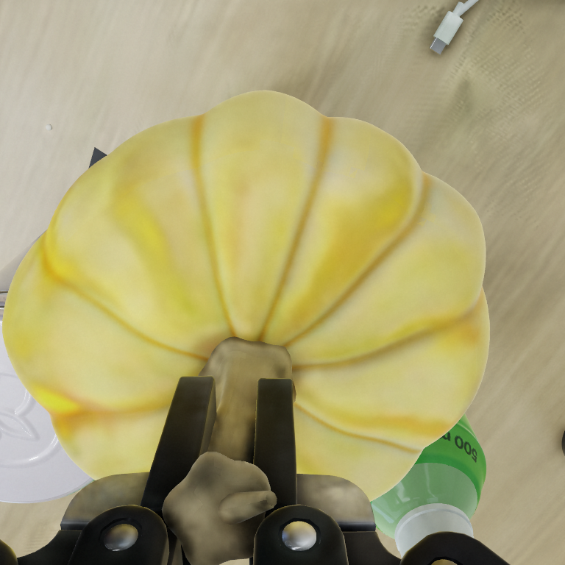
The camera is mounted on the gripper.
Operator: Which one is more distant from the lens: the white charging cable near column 452, row 20 or the surface at column 49, row 276?
Robot: white charging cable near column 452, row 20
Operator: I want to know how far the surface at column 507, row 224 is from the camera. (in centimetres) Round it.
Robot: 38
Operator: Which lies at a shorter distance from the camera: the surface at column 397, row 329 or the surface at column 187, row 542?
Robot: surface at column 187, row 542
Operator: Need depth of the surface at column 362, row 338 from the camera. (in centimetres) Round it.
Robot: 13
Operator: Going by depth from the camera, is the surface at column 304, row 318 the nearer one relative to the surface at column 247, row 535? Write 1 for yes and 0 for no.
Robot: 0
Operator: Based on this photo, what's the distance between the surface at column 187, row 542 and the white charging cable near column 452, row 20, in centimetres? Round it.
Robot: 33
